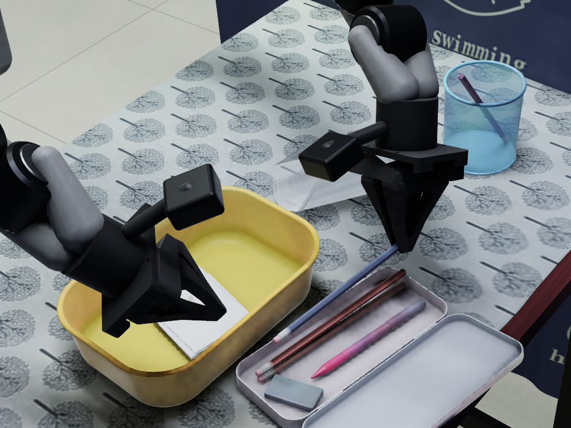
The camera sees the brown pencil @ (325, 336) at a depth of 985 mm.
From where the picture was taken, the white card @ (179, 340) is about 986 mm away.
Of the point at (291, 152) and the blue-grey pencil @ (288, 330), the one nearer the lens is the blue-grey pencil @ (288, 330).
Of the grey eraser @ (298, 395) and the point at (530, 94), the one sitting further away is the point at (530, 94).
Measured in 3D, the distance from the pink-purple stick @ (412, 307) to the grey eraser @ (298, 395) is 151 mm.
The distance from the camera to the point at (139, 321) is 851 mm.
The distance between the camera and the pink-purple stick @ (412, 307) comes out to 1003 mm.
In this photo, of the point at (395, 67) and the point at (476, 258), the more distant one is the point at (476, 258).
